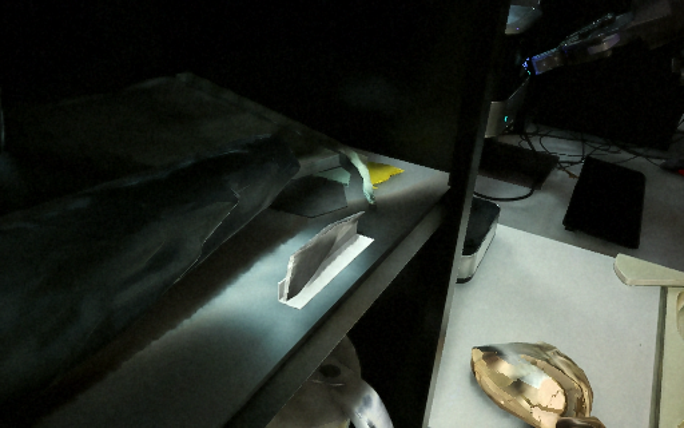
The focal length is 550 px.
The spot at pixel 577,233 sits 1.232 m from the camera.
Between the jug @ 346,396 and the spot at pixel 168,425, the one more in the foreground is the spot at pixel 168,425.
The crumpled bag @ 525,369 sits 0.580 m from the camera.
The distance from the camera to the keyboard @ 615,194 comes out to 1.367 m.
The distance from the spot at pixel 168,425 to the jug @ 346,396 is 0.262 m.
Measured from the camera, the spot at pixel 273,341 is 0.243 m away.
